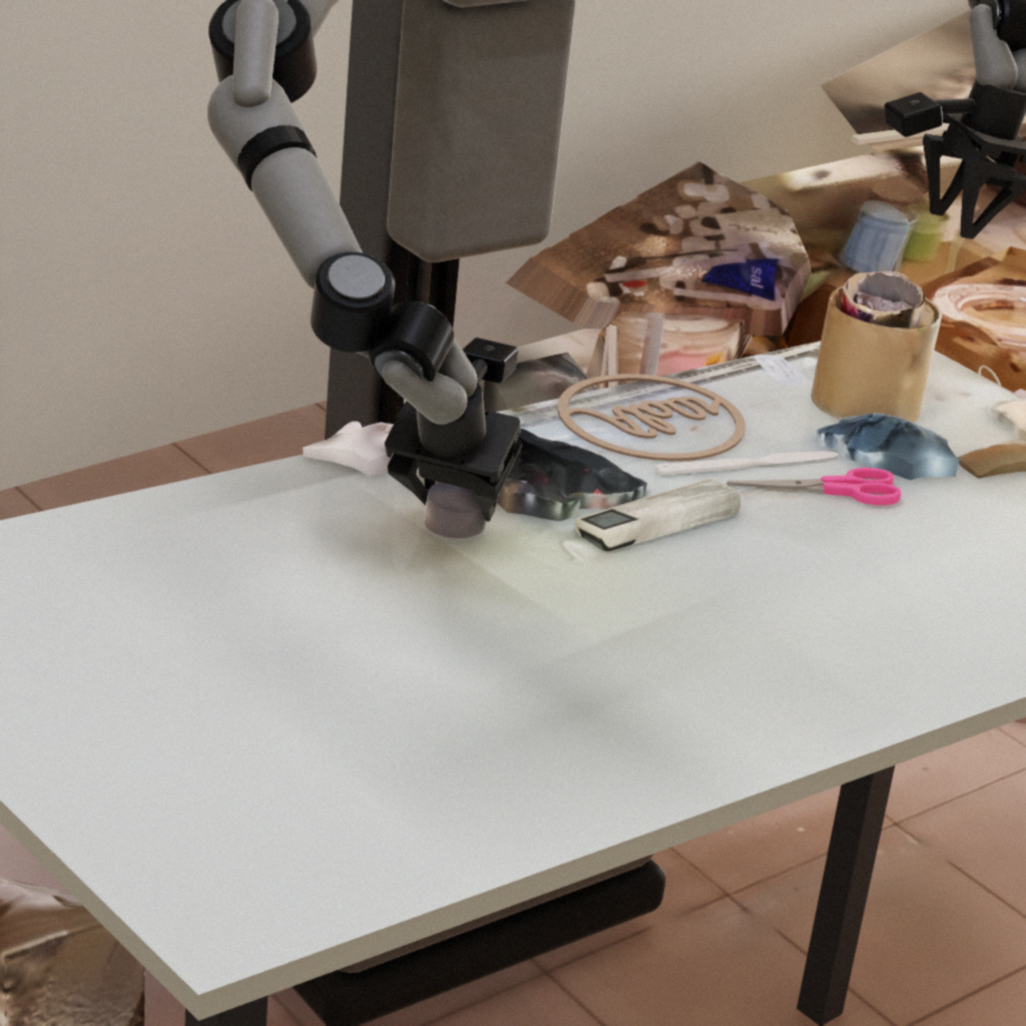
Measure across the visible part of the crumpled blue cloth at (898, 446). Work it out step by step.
Actual size: about 12.9 cm
Opposite edges: (830, 424), (957, 466)
Size in the image = sqrt((957 - 830)^2 + (466 - 424)^2) = 134 px
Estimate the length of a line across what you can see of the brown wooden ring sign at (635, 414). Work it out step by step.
Actual size: about 18.5 cm
Opposite edges: (558, 404), (745, 430)
Size in the image = sqrt((745 - 558)^2 + (430 - 404)^2) = 189 px
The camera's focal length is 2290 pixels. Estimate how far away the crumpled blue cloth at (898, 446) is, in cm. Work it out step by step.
Depth = focal length * actual size / size in the image = 2290 * 12.9 / 134 = 220.5 cm
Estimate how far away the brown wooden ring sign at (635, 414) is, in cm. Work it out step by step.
Depth = focal length * actual size / size in the image = 2290 * 18.5 / 189 = 224.2 cm
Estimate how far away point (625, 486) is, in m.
2.086
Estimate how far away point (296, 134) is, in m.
1.914
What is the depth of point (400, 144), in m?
2.371
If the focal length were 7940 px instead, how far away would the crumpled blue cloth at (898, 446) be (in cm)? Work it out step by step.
Depth = focal length * actual size / size in the image = 7940 * 12.9 / 134 = 764.4 cm
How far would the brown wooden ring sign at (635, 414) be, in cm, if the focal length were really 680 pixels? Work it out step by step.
Depth = focal length * actual size / size in the image = 680 * 18.5 / 189 = 66.6 cm
